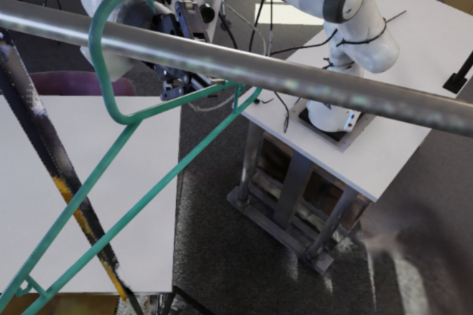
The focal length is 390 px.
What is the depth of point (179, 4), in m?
0.431
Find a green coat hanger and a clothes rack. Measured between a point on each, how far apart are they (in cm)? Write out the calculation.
Green coat hanger: pixel (101, 66), depth: about 26.1 cm
Clothes rack: pixel (464, 112), depth: about 27.6 cm
Offset in the image plane: about 25.4 cm
Depth offset = 27.6 - 26.1 = 1.5 cm
Distance = sqrt(offset in the image plane^2 + depth offset^2) = sqrt(25.4^2 + 1.5^2) = 25.4 cm
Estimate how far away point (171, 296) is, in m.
1.636
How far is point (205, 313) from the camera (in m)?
1.601
